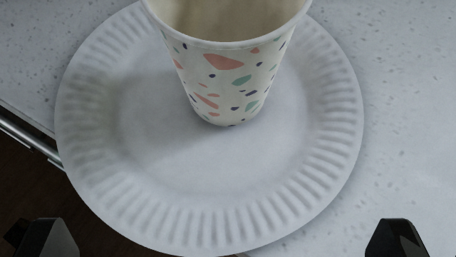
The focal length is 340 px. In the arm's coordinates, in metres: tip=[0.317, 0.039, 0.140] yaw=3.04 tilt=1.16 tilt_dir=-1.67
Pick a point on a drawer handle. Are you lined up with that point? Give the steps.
Drawer handle: pixel (19, 133)
Going straight down, the gripper lands at: (226, 245)
Gap right in the picture ≈ -0.207 m
Gap up in the picture ≈ 0.115 m
Picture right, in the arm's axes = (cos(yaw), sin(yaw)) = (cos(3.04), sin(3.04)) = (-0.995, 0.101)
Picture up, in the arm's axes = (-sin(yaw), cos(yaw)) = (-0.101, -0.995)
Move = gap right × picture right + gap up × picture up = -0.207 × (-0.995, 0.101) + 0.115 × (-0.101, -0.995) = (0.194, -0.135) m
New position = tip + move = (0.317, 0.039) + (0.194, -0.135) = (0.511, -0.096) m
Distance to move = √(0.194² + (-0.135)²) = 0.236 m
Lined up (within 0.02 m)? 0.236 ≥ 0.02, so no
